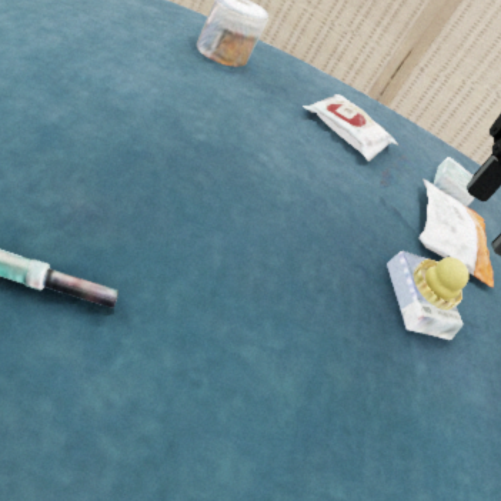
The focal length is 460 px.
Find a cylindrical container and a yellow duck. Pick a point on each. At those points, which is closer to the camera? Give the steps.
Cylindrical container: pixel (226, 29), depth ≈ 48.3 cm
Yellow duck: pixel (448, 286), depth ≈ 35.8 cm
Compare the depths: 35.8 < 48.3
Closer: yellow duck
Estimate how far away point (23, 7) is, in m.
0.420
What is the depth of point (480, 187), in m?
0.344
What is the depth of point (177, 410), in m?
0.240
